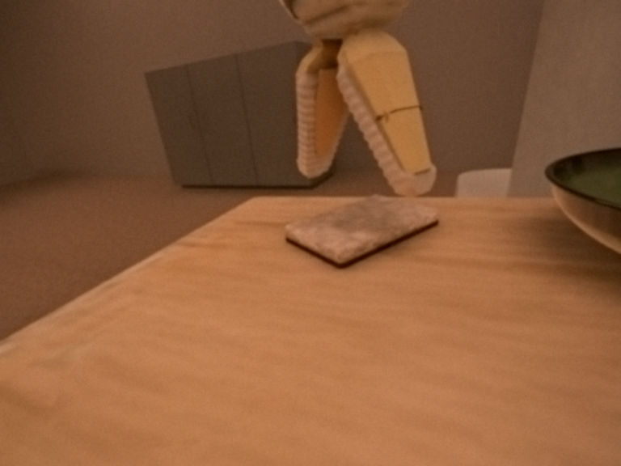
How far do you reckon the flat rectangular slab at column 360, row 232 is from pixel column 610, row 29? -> The flat rectangular slab at column 360, row 232 and pixel column 610, row 29 sit about 18.6 inches from each other.
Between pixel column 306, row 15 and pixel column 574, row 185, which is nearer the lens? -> Of pixel column 574, row 185 and pixel column 306, row 15, the lower depth value goes to pixel column 306, row 15.
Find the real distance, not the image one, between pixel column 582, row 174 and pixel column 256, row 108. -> Pixel column 256, row 108 lies at a distance from pixel column 582, row 174 of about 78.2 inches.
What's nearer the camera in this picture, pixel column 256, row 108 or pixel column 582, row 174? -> Comparing pixel column 256, row 108 with pixel column 582, row 174, the nearer to the camera is pixel column 582, row 174.
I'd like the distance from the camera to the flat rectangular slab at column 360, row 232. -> In camera coordinates, the flat rectangular slab at column 360, row 232 has a depth of 9.0 inches.
